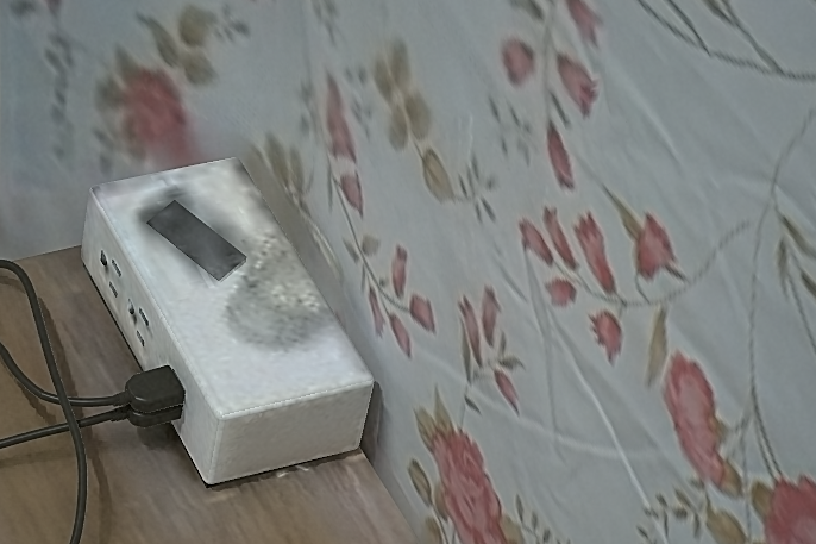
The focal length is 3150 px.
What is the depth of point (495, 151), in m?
1.12
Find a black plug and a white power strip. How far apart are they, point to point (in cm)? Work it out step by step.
Black plug: at (165, 385), depth: about 127.5 cm
White power strip: at (240, 369), depth: about 126.9 cm
Difference in the image plane: about 3.1 cm
Depth difference = 127.5 - 126.9 = 0.6 cm
Straight-line distance = sqrt(difference in the image plane^2 + depth difference^2) = sqrt(3.1^2 + 0.6^2) = 3.2 cm
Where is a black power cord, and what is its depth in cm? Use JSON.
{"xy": [68, 411], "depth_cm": 125.6}
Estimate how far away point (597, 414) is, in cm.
110.6
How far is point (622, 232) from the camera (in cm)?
105.2
